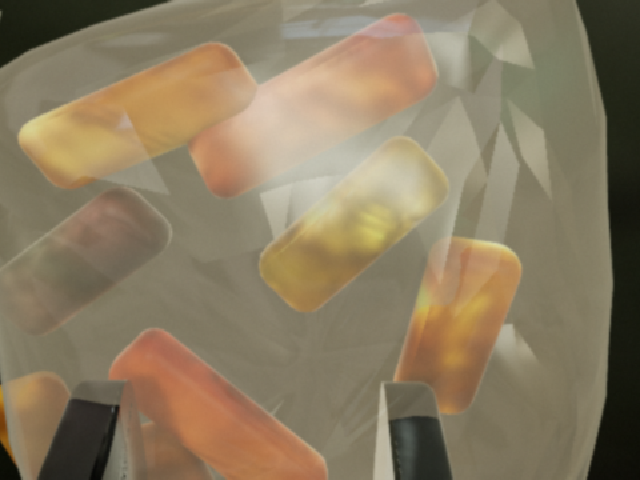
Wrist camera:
From the viewpoint of this photo, the point at (x=98, y=431) is 3 inches away.
Out of the point at (x=402, y=446) and the point at (x=0, y=2), closest to the camera is the point at (x=402, y=446).
Looking through the camera, the point at (x=612, y=58) is about 6 inches away.
Along the camera's viewing axis, the point at (x=91, y=408) is 4 inches out.
The depth at the point at (x=440, y=464) is 3 inches.
The camera is separated from the point at (x=420, y=459) by 3 inches.
The distance of the point at (x=612, y=58) from the point at (x=91, y=408) is about 5 inches.
The distance of the point at (x=0, y=2) from the point at (x=402, y=446) is about 5 inches.
